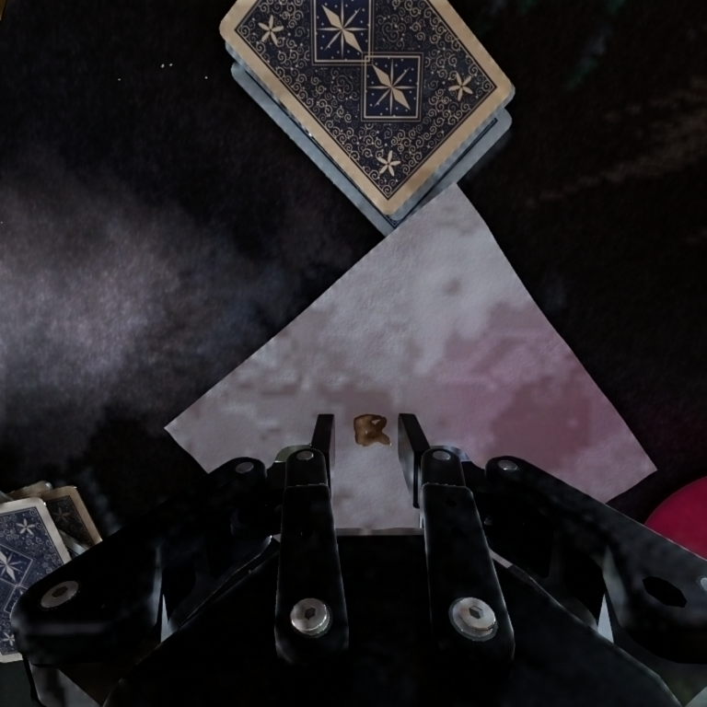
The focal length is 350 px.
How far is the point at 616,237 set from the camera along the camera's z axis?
14.5 cm

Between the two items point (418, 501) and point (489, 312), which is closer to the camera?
point (418, 501)

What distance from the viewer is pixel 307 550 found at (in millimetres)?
68

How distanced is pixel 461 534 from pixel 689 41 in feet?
0.63

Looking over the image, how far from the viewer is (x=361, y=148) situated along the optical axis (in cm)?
13.1

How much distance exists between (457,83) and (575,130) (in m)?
0.05

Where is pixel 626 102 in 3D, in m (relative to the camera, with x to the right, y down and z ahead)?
(0.105, -0.096, 0.134)

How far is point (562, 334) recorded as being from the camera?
15.4cm

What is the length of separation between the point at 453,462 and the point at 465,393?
0.177ft

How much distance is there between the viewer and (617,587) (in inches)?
2.66

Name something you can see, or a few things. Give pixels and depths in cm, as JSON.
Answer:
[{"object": "small brown food crumb", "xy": [365, 424], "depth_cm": 15.9}]

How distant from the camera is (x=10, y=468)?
17.1cm

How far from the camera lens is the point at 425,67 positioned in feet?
0.41

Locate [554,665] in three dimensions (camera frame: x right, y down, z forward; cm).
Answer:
(3.1, 4.8, 5.3)

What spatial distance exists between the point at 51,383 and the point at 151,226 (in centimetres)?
8.8

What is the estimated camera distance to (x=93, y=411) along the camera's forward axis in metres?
0.16

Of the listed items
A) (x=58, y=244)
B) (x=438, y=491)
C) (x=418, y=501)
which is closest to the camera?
(x=438, y=491)
